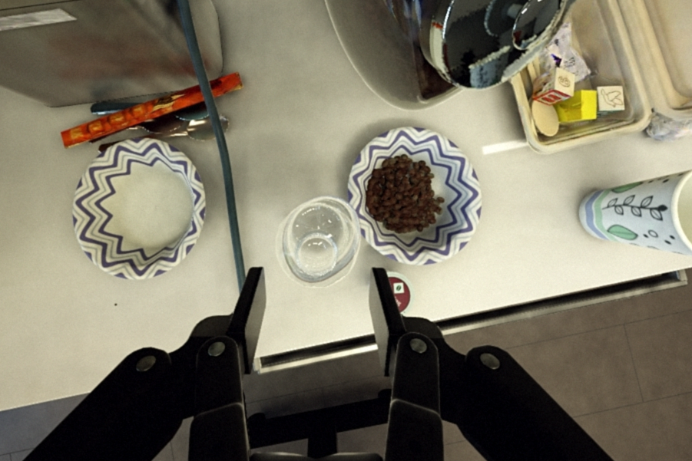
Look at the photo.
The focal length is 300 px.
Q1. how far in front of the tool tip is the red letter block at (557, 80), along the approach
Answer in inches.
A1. 9.4 in

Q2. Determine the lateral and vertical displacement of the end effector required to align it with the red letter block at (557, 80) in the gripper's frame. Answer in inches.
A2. 10.3 in right, 3.3 in up

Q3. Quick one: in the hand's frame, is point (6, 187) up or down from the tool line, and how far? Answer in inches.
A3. 1.5 in down

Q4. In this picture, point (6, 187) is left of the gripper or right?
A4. left

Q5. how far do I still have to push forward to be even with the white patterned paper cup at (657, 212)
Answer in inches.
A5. 5.3 in

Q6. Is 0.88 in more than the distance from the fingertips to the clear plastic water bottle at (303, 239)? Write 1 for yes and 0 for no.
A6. 0

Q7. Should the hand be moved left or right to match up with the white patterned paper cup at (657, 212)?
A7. right

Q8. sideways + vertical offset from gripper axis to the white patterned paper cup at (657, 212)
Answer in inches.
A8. 12.1 in right, 1.1 in down

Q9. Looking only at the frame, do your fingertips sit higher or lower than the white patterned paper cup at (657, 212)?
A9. lower

